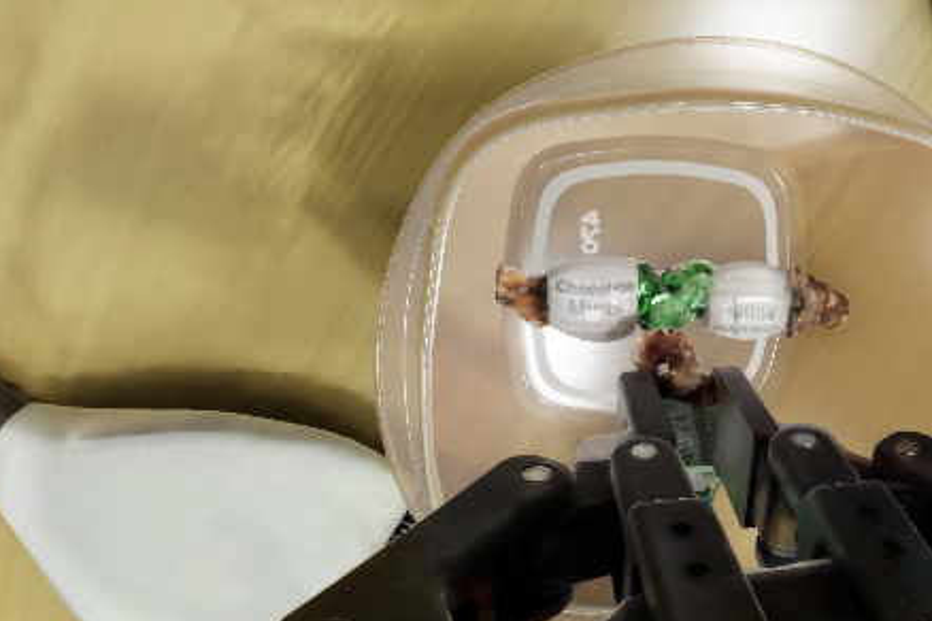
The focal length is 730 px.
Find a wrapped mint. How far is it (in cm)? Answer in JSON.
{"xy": [735, 292], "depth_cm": 17.8}
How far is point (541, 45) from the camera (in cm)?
18.1
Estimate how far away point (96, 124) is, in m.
0.186
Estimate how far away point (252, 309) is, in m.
0.200
